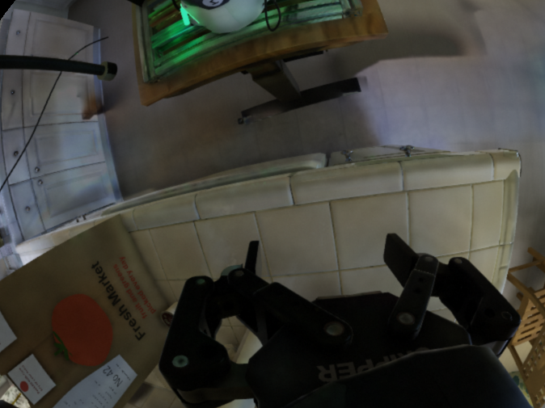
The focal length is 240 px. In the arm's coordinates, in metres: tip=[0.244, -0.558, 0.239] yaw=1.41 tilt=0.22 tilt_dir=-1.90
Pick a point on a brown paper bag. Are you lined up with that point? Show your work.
Brown paper bag: at (102, 305)
Going straight down, the gripper lands at: (326, 193)
Error right in the picture ≈ -0.371 m
Error up in the picture ≈ -0.163 m
Picture right, in the arm's axes = (cos(yaw), sin(yaw)) = (cos(1.41), sin(1.41)) = (0.160, 0.987)
Picture up, in the arm's axes = (-sin(yaw), cos(yaw)) = (-0.987, 0.160)
Move = error right * picture right + error up * picture up = -0.371 * (0.160, 0.987) + (-0.163) * (-0.987, 0.160) = (0.102, -0.392) m
Target = tip + move = (0.244, -0.558) + (0.102, -0.392) = (0.346, -0.950) m
Distance to move = sqrt(0.102^2 + (-0.392)^2) = 0.405 m
Lined up (within 0.02 m)? 0.405 >= 0.02, so no
